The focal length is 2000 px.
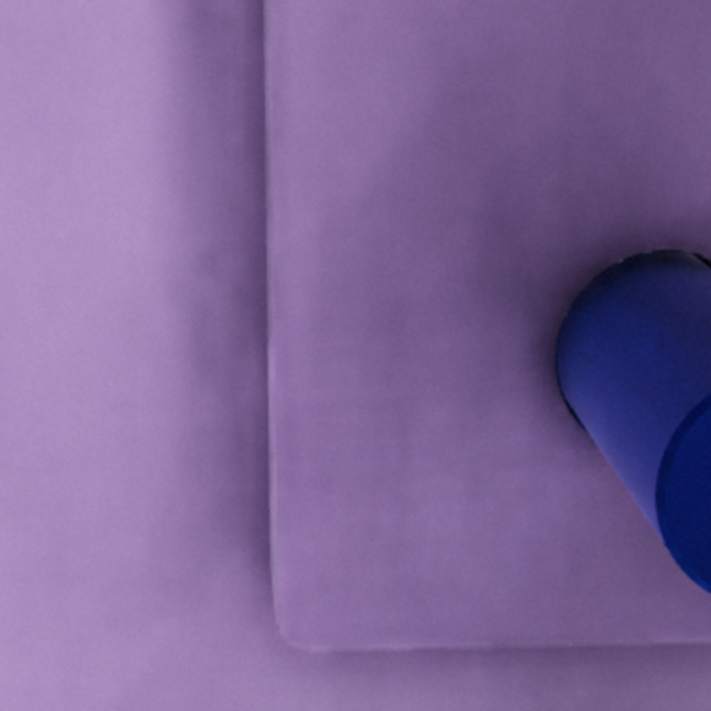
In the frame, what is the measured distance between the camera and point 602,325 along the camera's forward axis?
0.494 feet

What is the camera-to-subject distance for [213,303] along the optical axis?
6.72 inches

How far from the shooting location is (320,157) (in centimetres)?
15.5

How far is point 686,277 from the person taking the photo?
15.1 cm

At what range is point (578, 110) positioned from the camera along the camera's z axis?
0.155 metres

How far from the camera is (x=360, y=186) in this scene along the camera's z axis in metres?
0.156

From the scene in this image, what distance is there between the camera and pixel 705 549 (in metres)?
0.127

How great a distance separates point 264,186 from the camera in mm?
168

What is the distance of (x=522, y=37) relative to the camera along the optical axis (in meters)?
0.154
